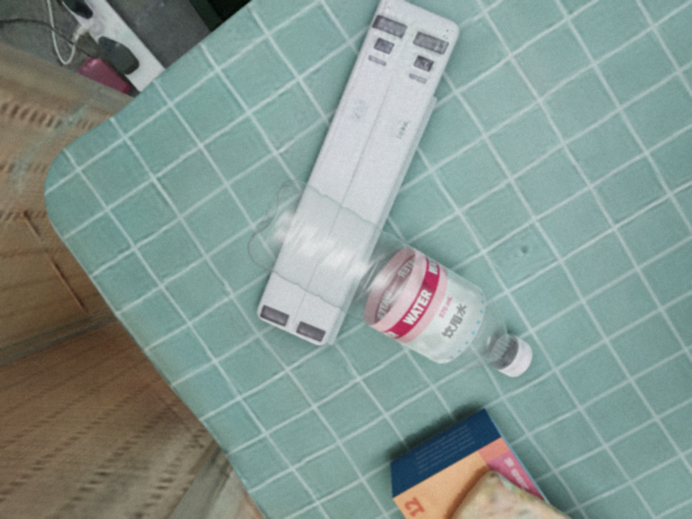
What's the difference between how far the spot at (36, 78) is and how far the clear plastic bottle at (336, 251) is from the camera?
roughly 153 mm
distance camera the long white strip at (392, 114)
roughly 298 mm
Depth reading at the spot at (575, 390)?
roughly 327 mm
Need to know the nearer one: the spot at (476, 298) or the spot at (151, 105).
the spot at (476, 298)
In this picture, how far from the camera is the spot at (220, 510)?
roughly 341 mm
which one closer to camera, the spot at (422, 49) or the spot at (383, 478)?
the spot at (422, 49)
